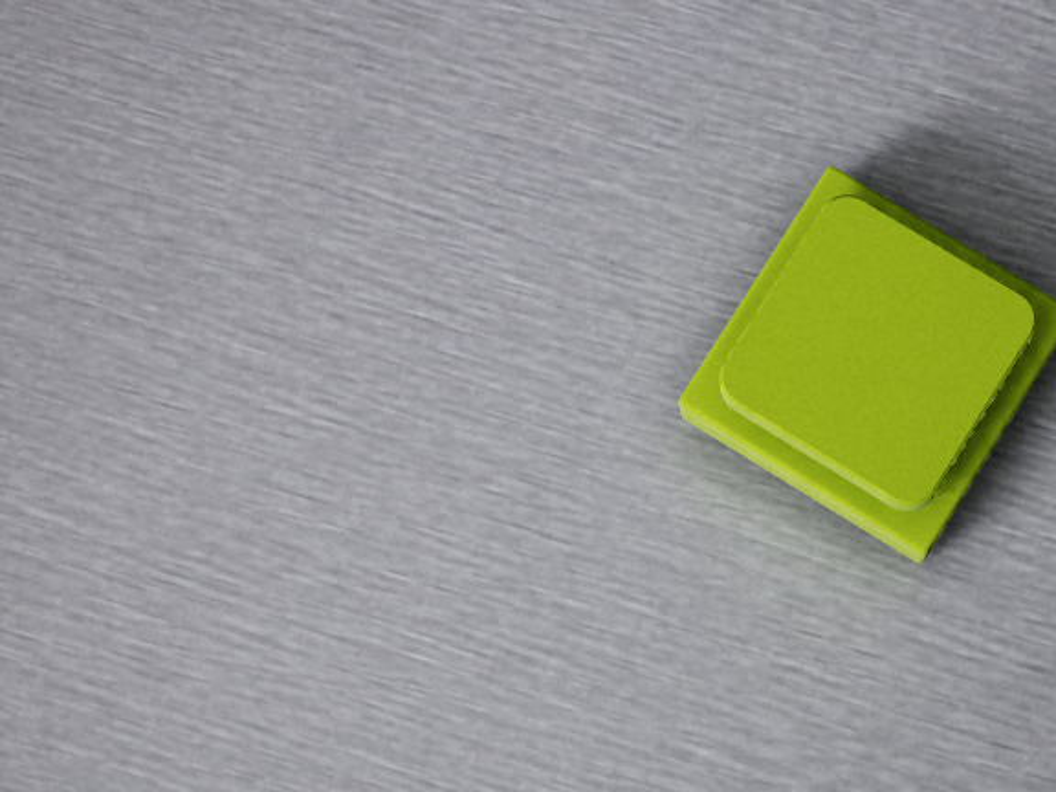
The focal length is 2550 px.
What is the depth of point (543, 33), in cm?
29.5
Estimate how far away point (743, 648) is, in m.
0.281
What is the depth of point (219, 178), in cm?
29.3
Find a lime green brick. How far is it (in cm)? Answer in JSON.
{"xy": [858, 369], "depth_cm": 27.2}
